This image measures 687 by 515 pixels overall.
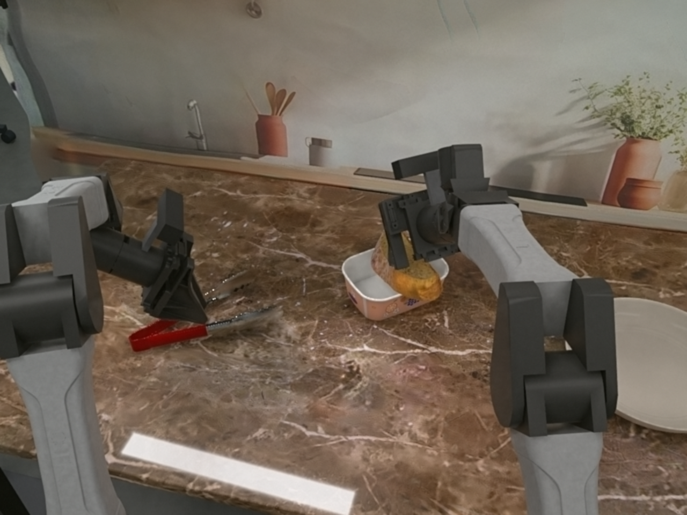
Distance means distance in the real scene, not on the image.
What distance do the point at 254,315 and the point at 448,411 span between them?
1.086ft

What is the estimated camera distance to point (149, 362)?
95.6 cm

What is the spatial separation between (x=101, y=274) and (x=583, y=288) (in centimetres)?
85.3

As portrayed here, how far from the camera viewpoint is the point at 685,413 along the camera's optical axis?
0.88 meters

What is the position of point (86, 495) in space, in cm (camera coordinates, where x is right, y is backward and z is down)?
(-23.2, -57.0, 21.5)

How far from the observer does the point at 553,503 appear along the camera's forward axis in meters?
0.52

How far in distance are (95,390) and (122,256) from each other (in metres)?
0.23

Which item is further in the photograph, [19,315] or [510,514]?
[510,514]

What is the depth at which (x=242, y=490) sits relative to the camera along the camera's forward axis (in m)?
0.80

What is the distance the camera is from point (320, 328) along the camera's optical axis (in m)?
1.01

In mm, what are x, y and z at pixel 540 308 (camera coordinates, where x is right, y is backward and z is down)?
(161, -518, 42)

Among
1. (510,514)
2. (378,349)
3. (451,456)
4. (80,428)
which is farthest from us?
(378,349)

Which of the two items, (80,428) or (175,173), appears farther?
(175,173)

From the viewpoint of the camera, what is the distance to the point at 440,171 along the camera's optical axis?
0.81 metres

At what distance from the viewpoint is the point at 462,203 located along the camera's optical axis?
0.72 meters

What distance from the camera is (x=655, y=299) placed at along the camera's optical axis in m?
1.07

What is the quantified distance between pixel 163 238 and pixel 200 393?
253 mm

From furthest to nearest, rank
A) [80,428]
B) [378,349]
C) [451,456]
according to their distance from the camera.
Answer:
[378,349] > [451,456] > [80,428]

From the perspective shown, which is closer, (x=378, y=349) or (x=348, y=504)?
(x=348, y=504)

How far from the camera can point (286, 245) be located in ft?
3.85

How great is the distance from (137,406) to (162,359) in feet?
0.29

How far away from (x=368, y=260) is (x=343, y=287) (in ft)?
0.21

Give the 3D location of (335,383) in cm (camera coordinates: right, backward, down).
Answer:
(-1.2, -92.7, 18.5)
